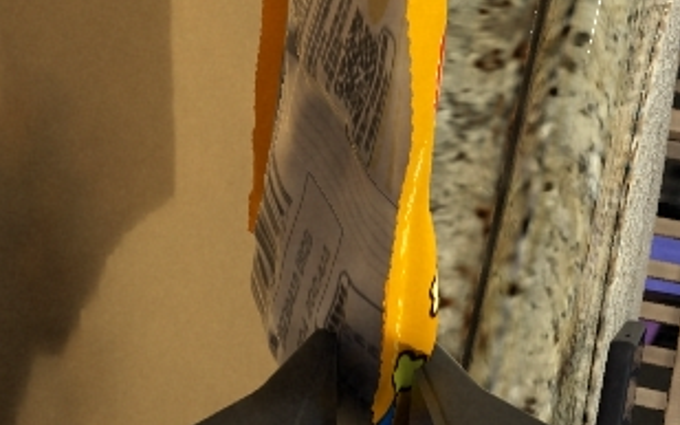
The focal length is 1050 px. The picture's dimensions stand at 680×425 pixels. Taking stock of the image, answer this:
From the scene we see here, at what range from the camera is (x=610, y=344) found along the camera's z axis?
1.794ft

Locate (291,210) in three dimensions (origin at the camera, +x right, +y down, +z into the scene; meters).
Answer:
(-0.007, 0.000, 0.152)

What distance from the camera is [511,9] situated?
0.433 meters

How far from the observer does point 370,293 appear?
0.127 meters

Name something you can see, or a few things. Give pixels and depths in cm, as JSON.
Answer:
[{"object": "woven placemat", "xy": [597, 366], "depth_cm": 50.4}]

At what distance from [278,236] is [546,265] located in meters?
0.245

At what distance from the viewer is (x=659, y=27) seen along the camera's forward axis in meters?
0.563

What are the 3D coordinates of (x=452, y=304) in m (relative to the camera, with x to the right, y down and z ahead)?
(0.043, 0.036, 0.404)

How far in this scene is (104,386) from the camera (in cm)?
23.1

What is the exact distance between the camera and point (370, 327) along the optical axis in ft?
0.423

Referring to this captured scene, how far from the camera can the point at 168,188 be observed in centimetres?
24.4

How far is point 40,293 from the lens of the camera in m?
0.204

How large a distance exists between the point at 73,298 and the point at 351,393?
0.096 meters

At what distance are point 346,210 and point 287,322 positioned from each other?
0.026m
